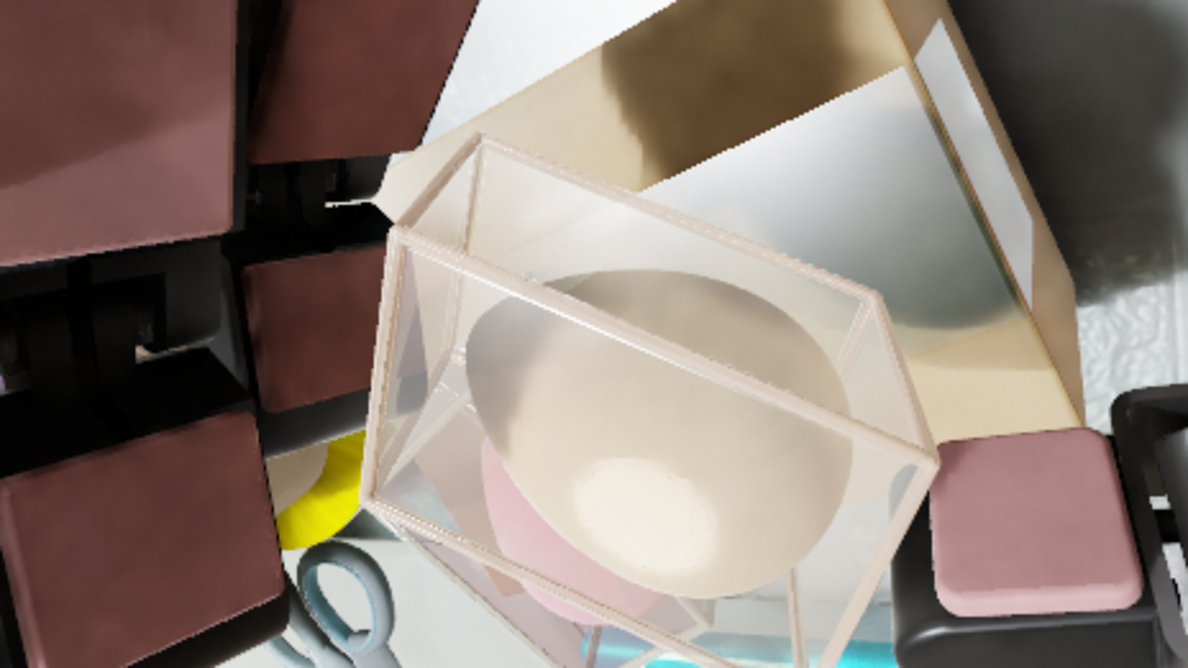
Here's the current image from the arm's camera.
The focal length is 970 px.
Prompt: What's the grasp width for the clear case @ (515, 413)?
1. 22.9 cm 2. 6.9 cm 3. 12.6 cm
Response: 2

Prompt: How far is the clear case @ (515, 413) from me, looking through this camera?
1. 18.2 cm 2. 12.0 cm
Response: 2

